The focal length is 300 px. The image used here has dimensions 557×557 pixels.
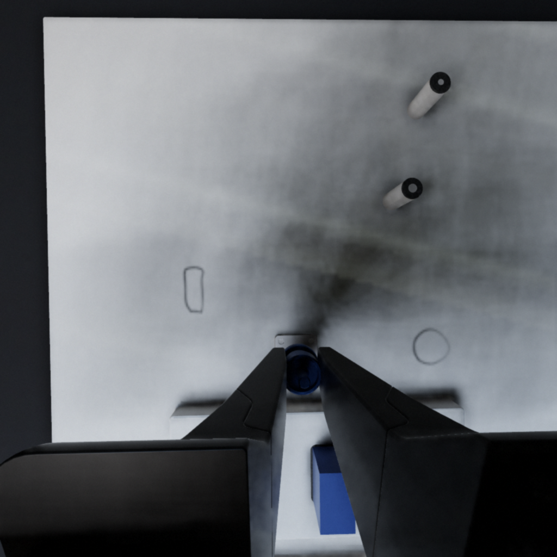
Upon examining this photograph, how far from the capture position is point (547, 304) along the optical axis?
0.426 ft

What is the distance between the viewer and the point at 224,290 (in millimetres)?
126

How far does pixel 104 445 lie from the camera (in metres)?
0.033

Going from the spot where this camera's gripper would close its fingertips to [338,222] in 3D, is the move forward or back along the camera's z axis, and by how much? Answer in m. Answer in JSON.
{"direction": "forward", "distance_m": 0.019}

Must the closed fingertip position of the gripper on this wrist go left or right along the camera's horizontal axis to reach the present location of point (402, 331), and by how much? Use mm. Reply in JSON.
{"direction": "right", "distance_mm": 46}

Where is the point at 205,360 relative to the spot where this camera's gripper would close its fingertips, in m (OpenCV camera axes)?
(-0.037, 0.004, 0.018)

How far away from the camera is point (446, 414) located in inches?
4.73

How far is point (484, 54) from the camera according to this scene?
12.8cm

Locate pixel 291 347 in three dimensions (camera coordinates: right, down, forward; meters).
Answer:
(0.005, 0.025, 0.112)

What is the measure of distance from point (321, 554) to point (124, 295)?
0.448 ft

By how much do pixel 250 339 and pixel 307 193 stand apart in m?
0.065

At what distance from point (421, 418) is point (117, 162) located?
0.137m

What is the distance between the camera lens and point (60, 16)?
0.129 metres

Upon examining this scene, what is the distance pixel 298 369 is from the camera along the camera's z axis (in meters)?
0.101

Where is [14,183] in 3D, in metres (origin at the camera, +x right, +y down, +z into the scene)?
(-0.113, -0.041, 0.129)

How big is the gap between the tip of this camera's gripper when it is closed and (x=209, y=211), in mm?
70

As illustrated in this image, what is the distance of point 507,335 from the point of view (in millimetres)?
129

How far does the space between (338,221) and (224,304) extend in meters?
0.059

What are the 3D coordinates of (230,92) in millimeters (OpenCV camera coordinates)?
(-20, -77, 125)

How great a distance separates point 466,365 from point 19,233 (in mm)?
199

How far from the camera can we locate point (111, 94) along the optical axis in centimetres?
12.4

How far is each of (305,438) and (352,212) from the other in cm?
9.3
